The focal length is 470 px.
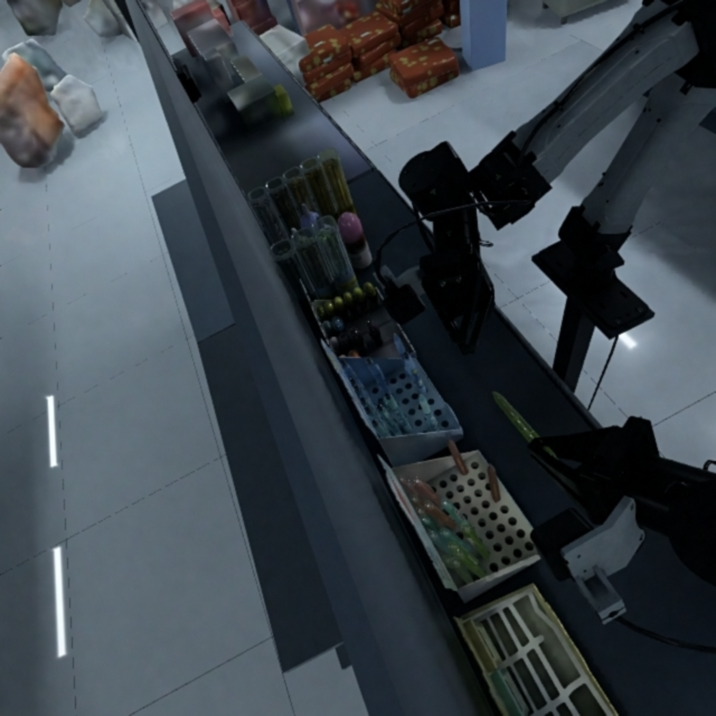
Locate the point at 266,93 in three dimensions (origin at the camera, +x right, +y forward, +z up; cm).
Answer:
(-25.8, 132.4, 75.0)

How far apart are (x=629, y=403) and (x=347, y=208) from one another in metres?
1.502

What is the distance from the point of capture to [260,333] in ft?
0.907

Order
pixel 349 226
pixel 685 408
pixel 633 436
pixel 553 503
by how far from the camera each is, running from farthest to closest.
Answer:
pixel 685 408 > pixel 349 226 > pixel 553 503 > pixel 633 436

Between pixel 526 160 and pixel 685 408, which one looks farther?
pixel 685 408

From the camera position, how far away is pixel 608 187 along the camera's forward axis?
0.629 metres

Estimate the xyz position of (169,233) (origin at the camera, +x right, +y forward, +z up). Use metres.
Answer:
(-0.663, 1.644, 0.439)

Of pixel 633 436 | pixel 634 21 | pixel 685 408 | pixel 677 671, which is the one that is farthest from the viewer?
pixel 685 408

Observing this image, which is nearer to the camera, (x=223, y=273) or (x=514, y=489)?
(x=223, y=273)

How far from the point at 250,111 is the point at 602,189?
1059mm

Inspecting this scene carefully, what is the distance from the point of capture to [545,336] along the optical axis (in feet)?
6.969

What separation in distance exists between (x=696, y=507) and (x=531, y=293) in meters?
2.135

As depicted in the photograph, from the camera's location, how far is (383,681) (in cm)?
17.0

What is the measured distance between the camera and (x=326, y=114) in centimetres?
134.2

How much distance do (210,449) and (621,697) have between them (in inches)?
78.21

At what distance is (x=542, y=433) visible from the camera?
706 millimetres

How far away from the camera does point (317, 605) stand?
2.919 feet

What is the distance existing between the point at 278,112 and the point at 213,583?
1.762 meters

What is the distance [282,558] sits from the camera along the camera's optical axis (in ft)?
3.126

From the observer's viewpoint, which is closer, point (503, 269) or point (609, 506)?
point (609, 506)

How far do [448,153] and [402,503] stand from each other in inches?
15.15

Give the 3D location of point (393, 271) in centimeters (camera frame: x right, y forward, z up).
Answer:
(7.2, 95.8, 17.8)

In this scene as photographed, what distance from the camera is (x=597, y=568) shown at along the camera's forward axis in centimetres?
34.6
